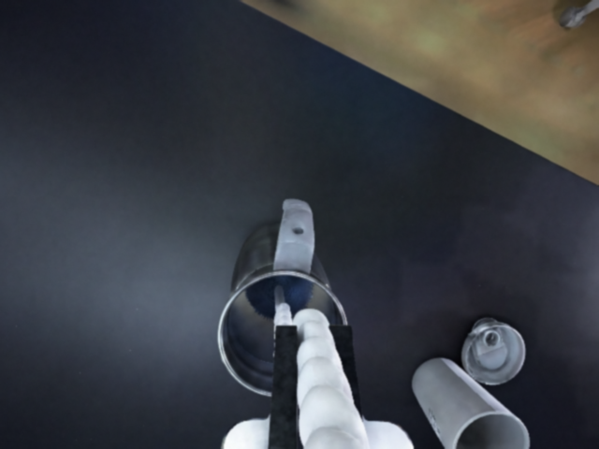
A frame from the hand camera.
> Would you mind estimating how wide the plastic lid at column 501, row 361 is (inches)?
approx. 3.5 inches
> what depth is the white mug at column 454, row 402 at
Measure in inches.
approx. 15.4 inches
